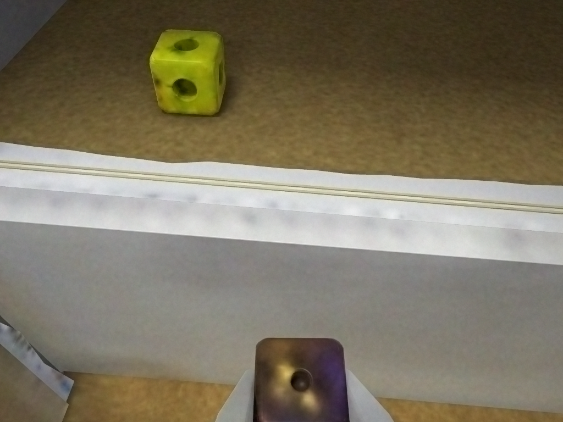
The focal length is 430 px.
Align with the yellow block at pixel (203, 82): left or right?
left
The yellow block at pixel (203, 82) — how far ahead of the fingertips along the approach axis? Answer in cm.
4.3 centimetres
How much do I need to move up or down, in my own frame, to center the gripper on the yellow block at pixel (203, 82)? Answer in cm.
15.6 centimetres up
